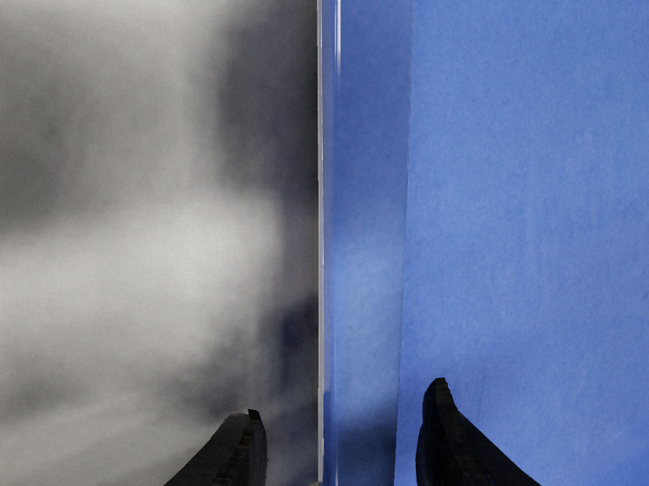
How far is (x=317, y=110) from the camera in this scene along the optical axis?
0.113 meters

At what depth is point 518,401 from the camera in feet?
0.554

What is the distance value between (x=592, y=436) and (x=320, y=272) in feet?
0.443

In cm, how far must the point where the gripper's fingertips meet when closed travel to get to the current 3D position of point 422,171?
5.6

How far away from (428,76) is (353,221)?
0.055 meters

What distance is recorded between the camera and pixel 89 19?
0.285ft

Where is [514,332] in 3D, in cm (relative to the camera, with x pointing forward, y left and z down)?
(16.0, -4.9, 2.3)

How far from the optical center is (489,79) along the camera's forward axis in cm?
13.2

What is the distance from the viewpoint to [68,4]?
3.34 inches

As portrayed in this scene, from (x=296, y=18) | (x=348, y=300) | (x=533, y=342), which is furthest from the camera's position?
(x=533, y=342)

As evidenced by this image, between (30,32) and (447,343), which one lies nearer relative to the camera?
(30,32)

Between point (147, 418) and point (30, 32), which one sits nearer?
point (30, 32)

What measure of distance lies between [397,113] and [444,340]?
0.259 feet

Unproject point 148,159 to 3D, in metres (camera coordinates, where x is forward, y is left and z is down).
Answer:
(0.096, 0.028, -0.013)

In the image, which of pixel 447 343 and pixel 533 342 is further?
pixel 533 342

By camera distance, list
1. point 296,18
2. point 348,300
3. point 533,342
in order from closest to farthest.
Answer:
point 348,300, point 296,18, point 533,342

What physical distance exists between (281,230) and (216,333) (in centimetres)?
2.2

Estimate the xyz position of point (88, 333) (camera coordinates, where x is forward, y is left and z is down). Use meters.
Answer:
(0.097, 0.037, 0.014)

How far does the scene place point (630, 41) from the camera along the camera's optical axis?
6.31 inches

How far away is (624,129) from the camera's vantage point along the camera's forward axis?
0.168 meters

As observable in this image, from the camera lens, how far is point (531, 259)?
0.514 ft

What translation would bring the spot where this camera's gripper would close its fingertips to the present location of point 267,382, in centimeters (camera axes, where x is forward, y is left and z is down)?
(0.9, 1.7, -1.0)

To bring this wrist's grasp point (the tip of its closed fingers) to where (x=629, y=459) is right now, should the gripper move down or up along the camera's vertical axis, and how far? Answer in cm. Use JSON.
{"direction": "down", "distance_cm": 4.1}

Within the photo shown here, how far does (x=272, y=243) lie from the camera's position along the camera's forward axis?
0.372 ft

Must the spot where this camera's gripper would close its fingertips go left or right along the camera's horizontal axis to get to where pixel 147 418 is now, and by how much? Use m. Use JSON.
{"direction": "left", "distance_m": 0.037}

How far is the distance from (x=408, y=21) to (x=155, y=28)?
0.131 feet

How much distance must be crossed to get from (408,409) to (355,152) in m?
0.085
